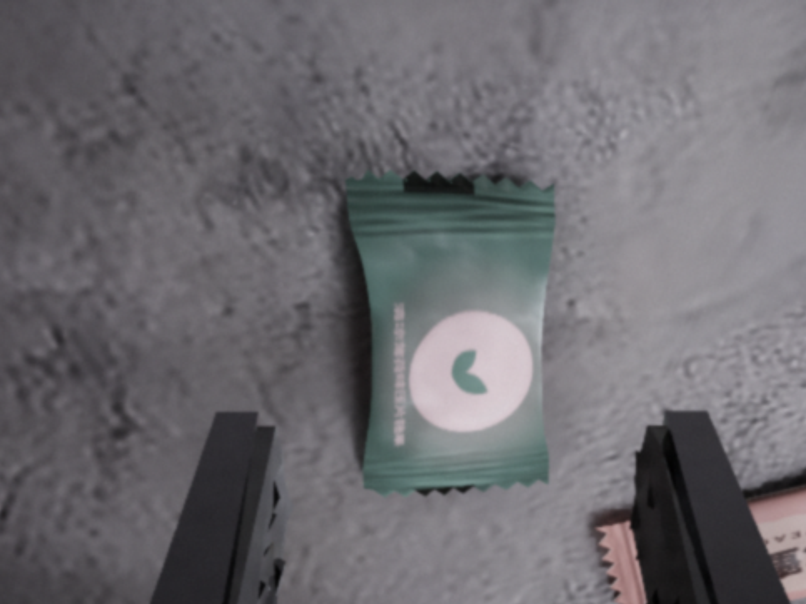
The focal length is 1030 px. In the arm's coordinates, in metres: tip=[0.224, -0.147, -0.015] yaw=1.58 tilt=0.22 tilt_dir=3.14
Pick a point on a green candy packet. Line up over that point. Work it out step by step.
Green candy packet: pixel (458, 276)
Where the gripper would land: (452, 341)
Offset right in the picture ≈ 0.001 m
Offset up in the picture ≈ 0.009 m
Picture right, in the arm's axes = (cos(yaw), sin(yaw)) = (cos(1.58), sin(1.58)) = (-0.009, 1.000)
Picture up, in the arm's axes = (-sin(yaw), cos(yaw)) = (-1.000, -0.009)
Move = offset right × picture right + offset up × picture up = 0.001 × (-0.009, 1.000) + 0.009 × (-1.000, -0.009) = (-0.009, 0.001) m
Target = tip + move = (0.224, -0.147) + (-0.009, 0.001) = (0.215, -0.146) m
Length of the move = √((-0.009)² + 0.001²) = 0.009 m
Lined up before the move (within 0.02 m)? 0.009 < 0.02, so yes
